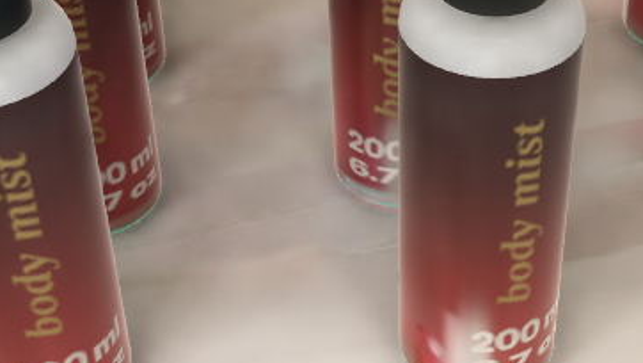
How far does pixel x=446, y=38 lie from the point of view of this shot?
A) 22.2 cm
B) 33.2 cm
B)
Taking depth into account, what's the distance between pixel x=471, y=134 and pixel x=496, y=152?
0.8 cm
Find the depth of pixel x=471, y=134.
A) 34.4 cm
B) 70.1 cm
A)
